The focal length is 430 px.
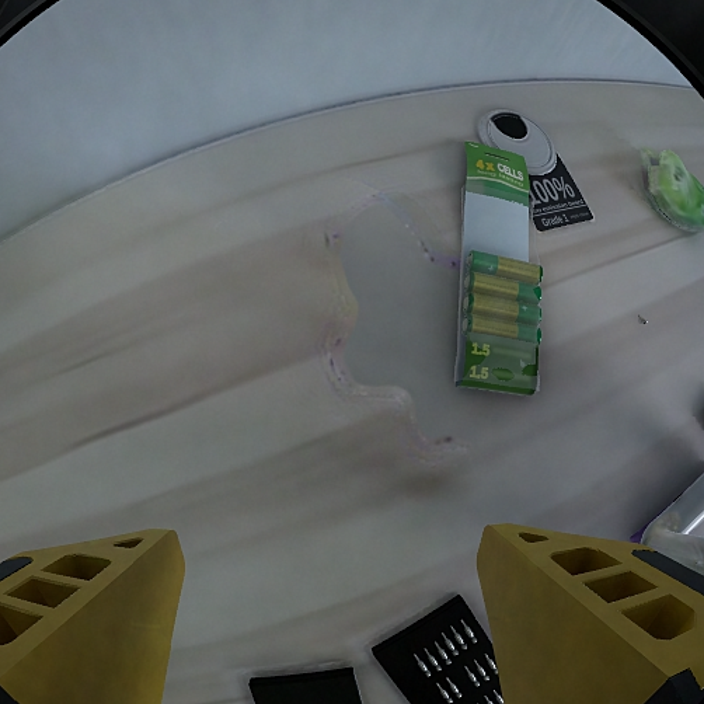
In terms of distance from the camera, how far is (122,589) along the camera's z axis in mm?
59

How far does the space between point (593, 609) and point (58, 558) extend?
92 millimetres

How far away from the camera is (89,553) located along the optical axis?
0.065m

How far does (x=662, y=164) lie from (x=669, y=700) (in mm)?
398

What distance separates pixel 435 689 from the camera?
0.656ft

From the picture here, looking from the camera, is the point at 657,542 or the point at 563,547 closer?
the point at 563,547

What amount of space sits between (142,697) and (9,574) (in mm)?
36

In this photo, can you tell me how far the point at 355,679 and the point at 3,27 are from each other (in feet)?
0.914

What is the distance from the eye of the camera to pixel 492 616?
8.0 cm

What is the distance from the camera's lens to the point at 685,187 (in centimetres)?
27.0

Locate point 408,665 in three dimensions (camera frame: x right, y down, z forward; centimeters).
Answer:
(3.7, 18.4, 20.3)

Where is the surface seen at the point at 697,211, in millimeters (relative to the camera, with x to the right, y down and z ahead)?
(307, -129, 278)

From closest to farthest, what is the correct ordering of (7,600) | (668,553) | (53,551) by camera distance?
(7,600), (53,551), (668,553)

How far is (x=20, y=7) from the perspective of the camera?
0.008 meters

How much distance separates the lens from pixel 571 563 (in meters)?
0.070

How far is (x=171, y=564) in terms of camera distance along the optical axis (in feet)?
0.269

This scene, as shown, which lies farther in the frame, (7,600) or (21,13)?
(7,600)

